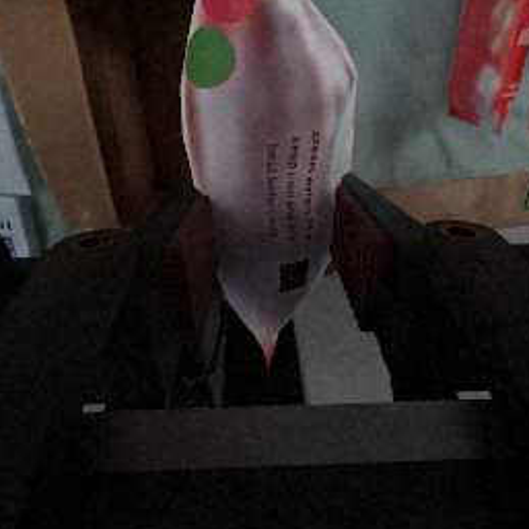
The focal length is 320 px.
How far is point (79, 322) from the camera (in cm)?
3.1
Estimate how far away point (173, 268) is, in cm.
6.0
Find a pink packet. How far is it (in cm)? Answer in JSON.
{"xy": [276, 202], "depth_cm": 8.5}
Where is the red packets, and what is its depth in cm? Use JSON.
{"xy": [507, 46], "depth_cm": 29.4}
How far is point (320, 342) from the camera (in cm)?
138.6
